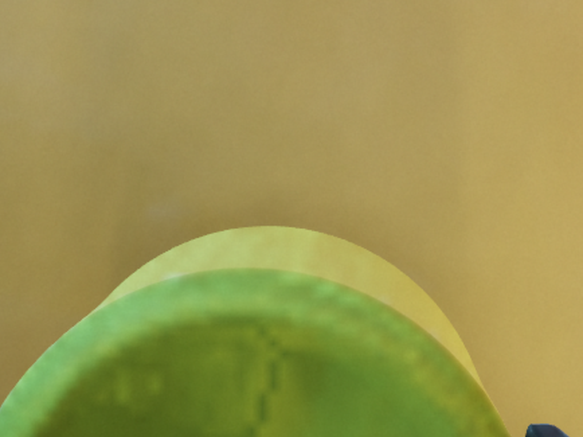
The camera is separated from the spot at (317,340) by 9.1 cm.
The spot at (26,428) lies at roughly 9.1 cm from the camera.
The spot at (18,413) lies at a distance from the spot at (566,316) of about 14.6 cm.
